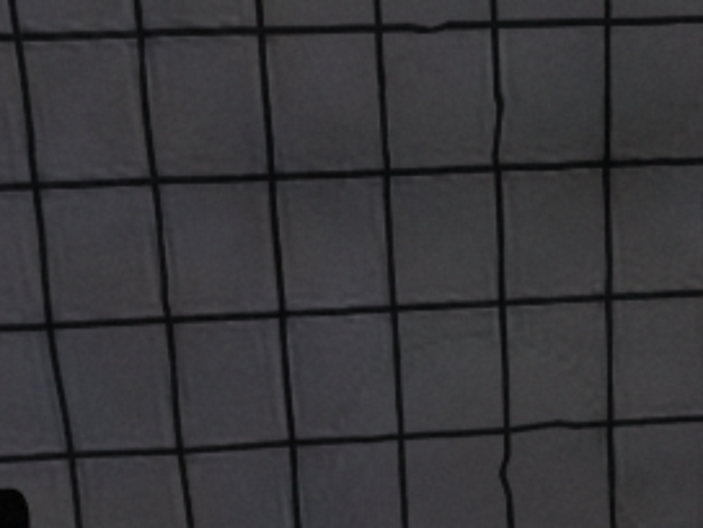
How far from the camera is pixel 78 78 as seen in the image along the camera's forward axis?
246mm

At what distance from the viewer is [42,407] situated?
0.27 m

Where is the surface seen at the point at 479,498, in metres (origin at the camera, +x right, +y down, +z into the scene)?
(0.048, 0.086, 0.270)

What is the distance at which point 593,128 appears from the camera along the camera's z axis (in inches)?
9.58

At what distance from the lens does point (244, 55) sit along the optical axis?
24.2cm

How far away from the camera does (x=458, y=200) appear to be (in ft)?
0.82

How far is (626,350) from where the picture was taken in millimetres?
257

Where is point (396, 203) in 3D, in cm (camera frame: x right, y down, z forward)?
(1.7, -2.1, 25.0)

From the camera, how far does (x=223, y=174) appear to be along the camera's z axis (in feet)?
0.82

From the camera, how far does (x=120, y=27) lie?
243mm

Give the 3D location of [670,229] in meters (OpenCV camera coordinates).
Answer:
(0.114, -0.012, 0.248)

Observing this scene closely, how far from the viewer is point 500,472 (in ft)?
0.88
